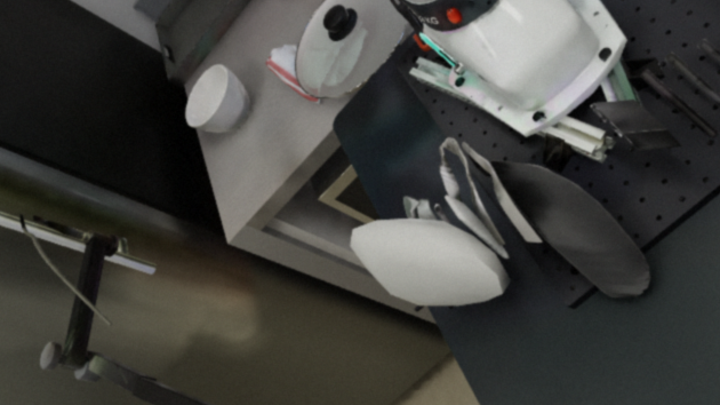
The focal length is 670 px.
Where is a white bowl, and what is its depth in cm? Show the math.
Pixel: (226, 100)
Edges: (205, 130), (233, 74)
Apparent span = sqrt((233 - 205)^2 + (130 - 74)^2) = 63 px
True span: about 11.6 cm
Depth = focal length * true span / apparent span = 670 * 11.6 / 63 = 123.4 cm
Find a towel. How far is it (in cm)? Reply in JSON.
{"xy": [286, 54], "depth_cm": 118.3}
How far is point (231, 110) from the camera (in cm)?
124.2
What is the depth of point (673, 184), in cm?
61.2
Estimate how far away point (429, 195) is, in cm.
83.0
